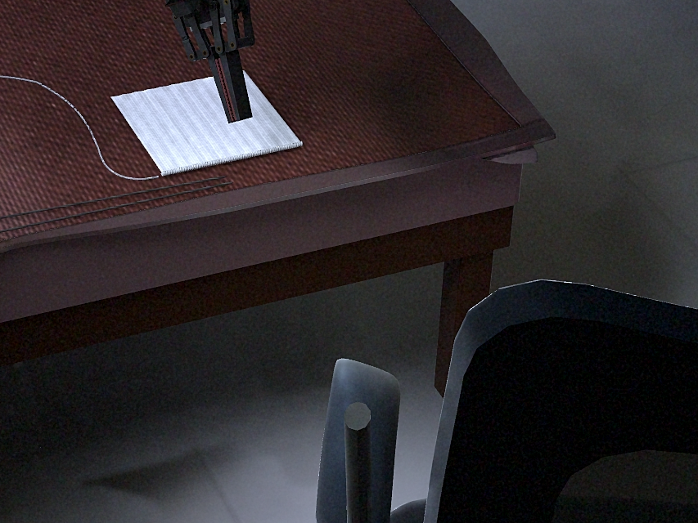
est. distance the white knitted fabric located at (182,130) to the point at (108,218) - 0.18 m.
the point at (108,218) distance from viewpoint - 2.05 m.
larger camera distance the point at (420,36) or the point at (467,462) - The point at (420,36).
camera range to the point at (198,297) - 2.17 m.
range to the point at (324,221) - 2.17 m.
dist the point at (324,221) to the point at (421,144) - 0.14 m.
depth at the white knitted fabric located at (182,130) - 2.18 m.
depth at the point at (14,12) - 2.39 m.
